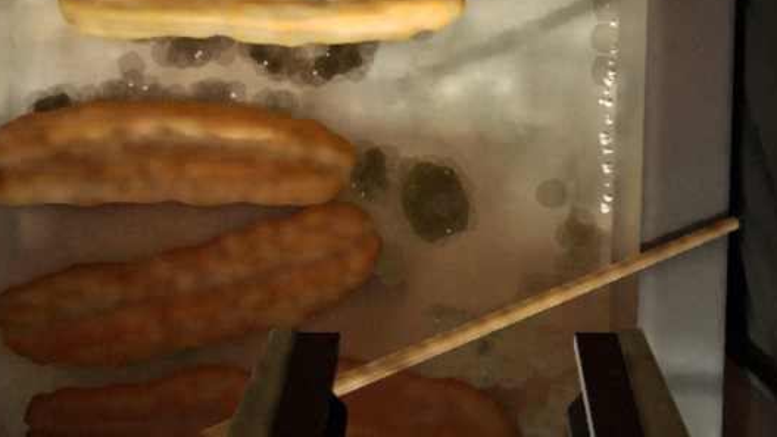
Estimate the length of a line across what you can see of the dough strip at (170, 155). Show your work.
True size ~ 6.8 cm
Endpoints: (170, 98), (170, 200)
Apparent size = 200 - 98 = 102 px
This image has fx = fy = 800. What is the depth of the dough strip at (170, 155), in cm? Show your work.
Distance from the camera = focal length * true size / apparent size = 800 * 6.8 / 102 = 53.3 cm
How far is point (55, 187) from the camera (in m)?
0.538
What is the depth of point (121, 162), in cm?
53.1
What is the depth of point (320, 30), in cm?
52.2
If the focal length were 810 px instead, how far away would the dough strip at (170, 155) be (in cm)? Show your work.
Distance from the camera = focal length * true size / apparent size = 810 * 6.8 / 102 = 54.0 cm
